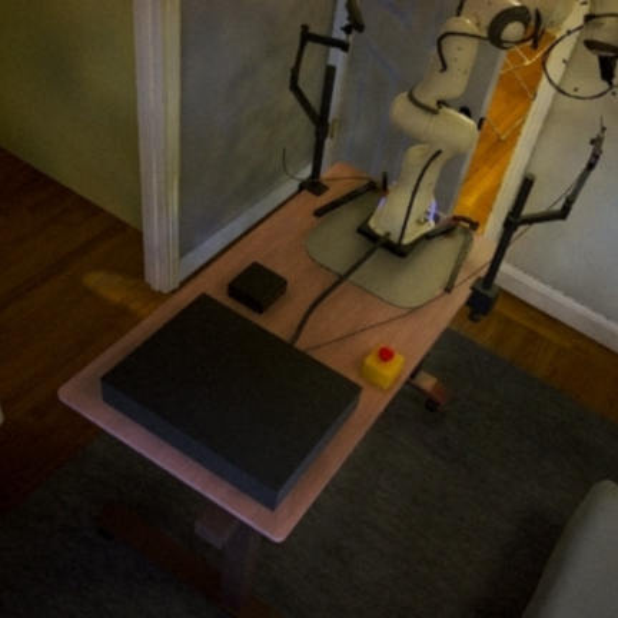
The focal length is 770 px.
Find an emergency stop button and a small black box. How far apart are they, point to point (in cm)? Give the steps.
Emergency stop button: pixel (384, 364), depth ≈ 194.2 cm
Small black box: pixel (259, 298), depth ≈ 201.1 cm
Difference across the image ≈ 36.8 cm
Depth difference = 201.1 - 194.2 = 6.9 cm
Total distance = √(difference across the image² + depth difference²) = √(36.8² + 6.9²) = 37.4 cm
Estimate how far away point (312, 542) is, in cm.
247.7
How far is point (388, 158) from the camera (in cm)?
319.0
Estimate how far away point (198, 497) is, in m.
2.498
